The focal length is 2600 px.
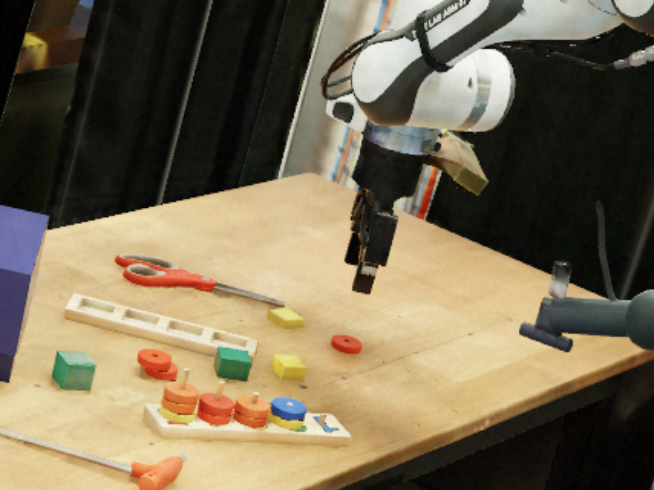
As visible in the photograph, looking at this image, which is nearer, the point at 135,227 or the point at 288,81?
the point at 135,227

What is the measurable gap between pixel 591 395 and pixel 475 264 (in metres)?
0.27

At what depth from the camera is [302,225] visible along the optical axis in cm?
336.6

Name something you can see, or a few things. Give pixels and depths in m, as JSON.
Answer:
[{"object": "scissors", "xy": [141, 274], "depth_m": 3.039}, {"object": "green block", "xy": [236, 369], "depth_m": 2.800}, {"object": "disc", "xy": [255, 409], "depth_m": 2.652}, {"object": "wooden tray", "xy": [201, 343], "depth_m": 2.848}]

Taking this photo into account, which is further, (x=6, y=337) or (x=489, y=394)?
(x=489, y=394)

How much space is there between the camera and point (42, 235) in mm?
2731

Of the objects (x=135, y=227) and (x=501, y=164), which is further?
(x=501, y=164)

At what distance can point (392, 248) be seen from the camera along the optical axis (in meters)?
3.37

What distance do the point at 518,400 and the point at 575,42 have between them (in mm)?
691

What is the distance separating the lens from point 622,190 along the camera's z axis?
351.6cm

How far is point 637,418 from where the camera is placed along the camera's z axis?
3.50 m

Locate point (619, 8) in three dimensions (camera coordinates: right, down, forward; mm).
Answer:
(276, -223, 2453)

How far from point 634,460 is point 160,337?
92.0 centimetres

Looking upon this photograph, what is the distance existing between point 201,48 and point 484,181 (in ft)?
2.31

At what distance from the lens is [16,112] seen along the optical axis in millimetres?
3670

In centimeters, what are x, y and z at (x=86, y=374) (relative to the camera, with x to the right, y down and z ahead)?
(-24.7, 13.3, 267.2)

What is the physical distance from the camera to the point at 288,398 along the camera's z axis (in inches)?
106.30

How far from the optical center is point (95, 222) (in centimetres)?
318.5
